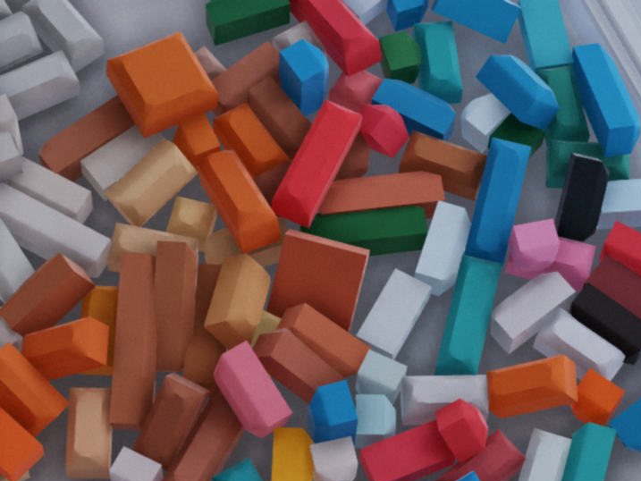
What's the actual width across the orange brick at (153, 93)? Reply in plain English.

Around 0.015 meters, I'd say.

How far is the orange brick at (153, 93) away from the brown brick at (51, 287)? Reply in plain English.

0.038 meters or so.

Give the depth of the brown brick at (51, 287) relative to the camera. Reply in plain English.

Around 0.383 meters.

